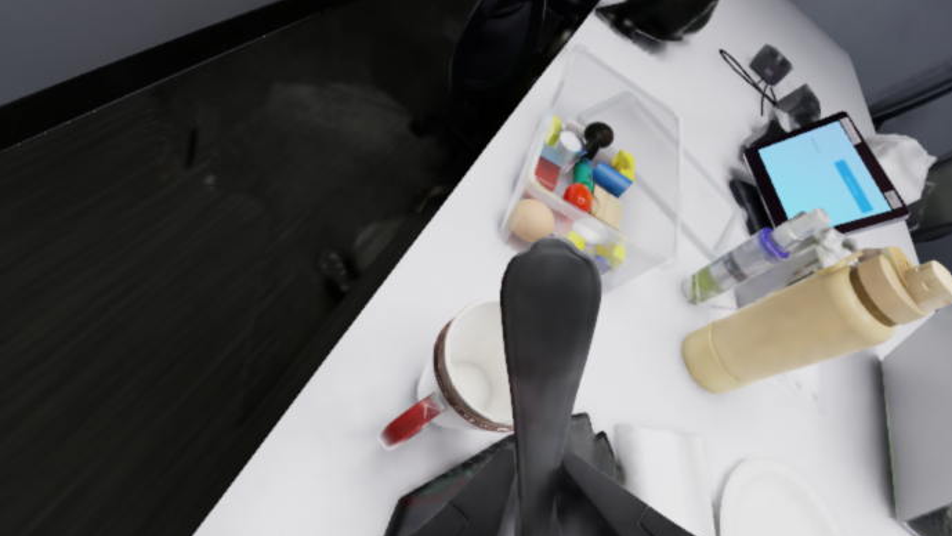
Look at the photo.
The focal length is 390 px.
required lateral move for the tan water bottle located at (800, 310): Right.
fingertip distance (the white mug located at (440, 409)): 17.6 cm.
